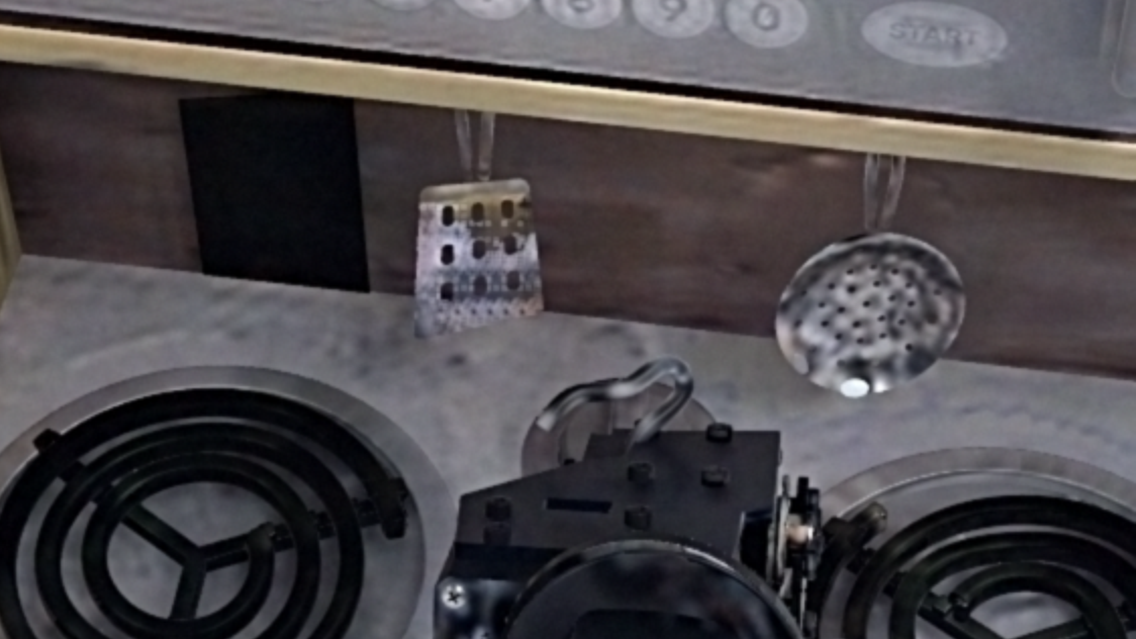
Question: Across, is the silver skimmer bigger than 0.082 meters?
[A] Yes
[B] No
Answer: B

